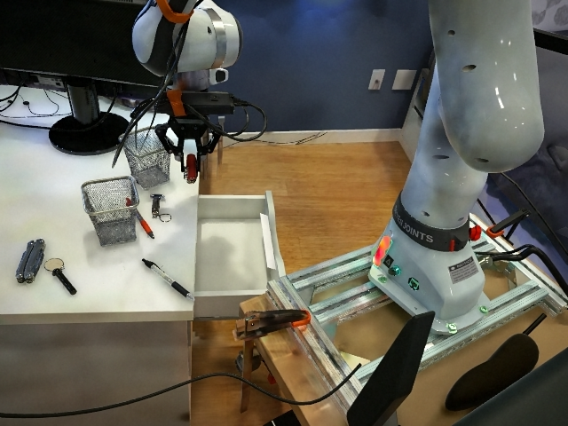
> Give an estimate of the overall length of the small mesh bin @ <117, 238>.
Around 5.3 inches.
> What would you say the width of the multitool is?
Around 1.7 inches.
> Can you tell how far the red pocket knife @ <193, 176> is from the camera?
Around 36.7 inches.
